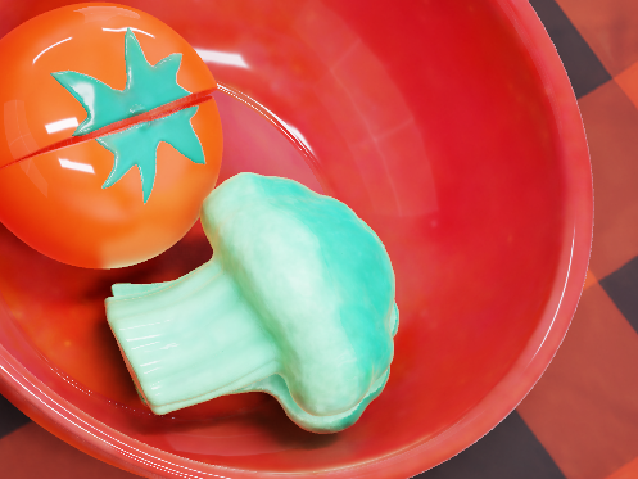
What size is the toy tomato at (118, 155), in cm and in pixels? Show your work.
Real size ≈ 5.8 cm
Opposite edges: (1, 38), (191, 228)
Size in pixels = √((191 - 1)² + (228 - 38)²) = 269 px
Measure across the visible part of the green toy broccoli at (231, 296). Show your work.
Real size ≈ 6.2 cm
Opposite edges: (122, 283), (399, 316)
Size in pixels = √((399 - 122)² + (316 - 283)²) = 279 px
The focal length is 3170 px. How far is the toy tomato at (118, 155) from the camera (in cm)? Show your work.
Depth = focal length × real size / size in pixels = 3170 × 5.8 / 269 = 68.3 cm
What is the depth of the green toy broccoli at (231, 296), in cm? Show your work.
Depth = focal length × real size / size in pixels = 3170 × 6.2 / 279 = 70.4 cm
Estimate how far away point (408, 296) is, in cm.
72.5
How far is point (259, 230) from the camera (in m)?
0.673
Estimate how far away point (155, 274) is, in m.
0.716
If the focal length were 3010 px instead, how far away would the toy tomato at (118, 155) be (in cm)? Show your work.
Depth = focal length × real size / size in pixels = 3010 × 5.8 / 269 = 64.9 cm
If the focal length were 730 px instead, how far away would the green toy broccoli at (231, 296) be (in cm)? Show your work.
Depth = focal length × real size / size in pixels = 730 × 6.2 / 279 = 16.2 cm
